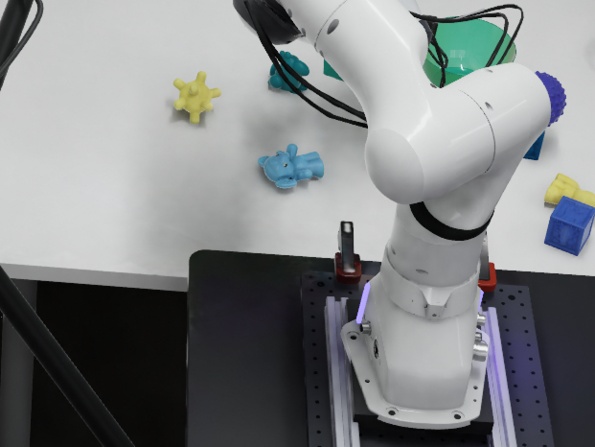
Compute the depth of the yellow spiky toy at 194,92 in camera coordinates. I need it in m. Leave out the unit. 3.15
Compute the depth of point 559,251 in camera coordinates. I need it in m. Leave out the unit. 3.06
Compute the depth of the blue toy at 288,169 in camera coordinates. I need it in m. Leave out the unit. 3.09
